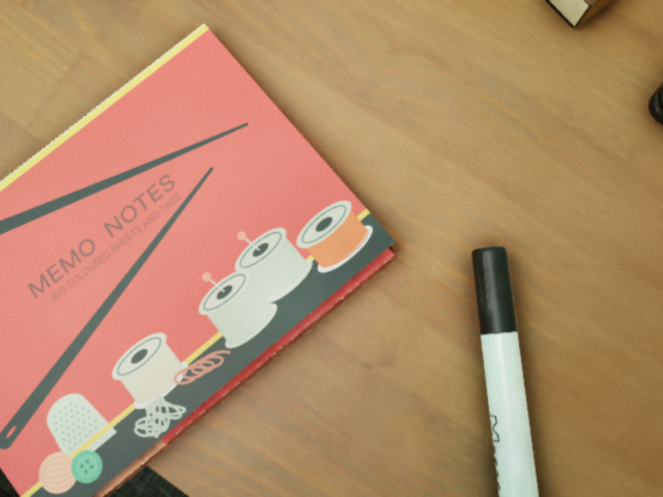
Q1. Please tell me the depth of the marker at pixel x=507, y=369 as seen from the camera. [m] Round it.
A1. 0.24 meters

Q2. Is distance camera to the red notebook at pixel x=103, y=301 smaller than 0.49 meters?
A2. yes

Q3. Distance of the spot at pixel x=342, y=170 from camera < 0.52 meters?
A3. yes

